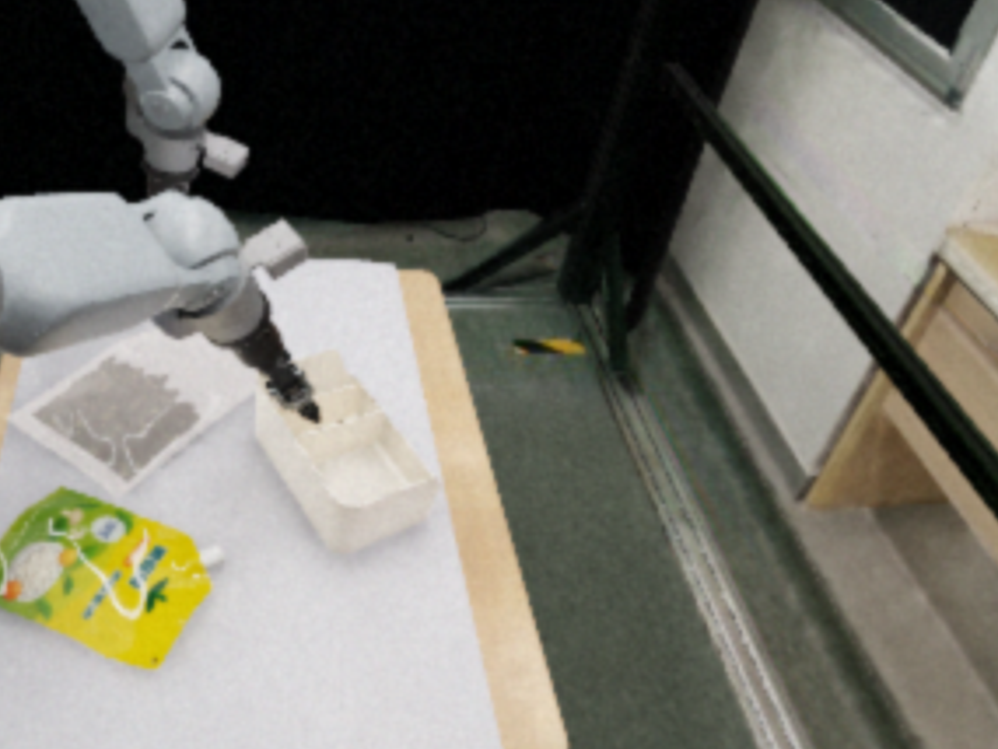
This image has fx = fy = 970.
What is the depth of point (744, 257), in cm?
237.0
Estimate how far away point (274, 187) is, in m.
2.57
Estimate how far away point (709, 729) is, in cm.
166.7
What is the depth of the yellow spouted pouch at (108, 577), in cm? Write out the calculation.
Physical size ≈ 20.2 cm
Opposite edges: (5, 532), (191, 615)
Size in pixels = √((191 − 5)² + (615 − 532)²) = 204 px
Distance from the camera = focal length × physical size ÷ size in pixels = 970 × 20.2 ÷ 204 = 96.0 cm
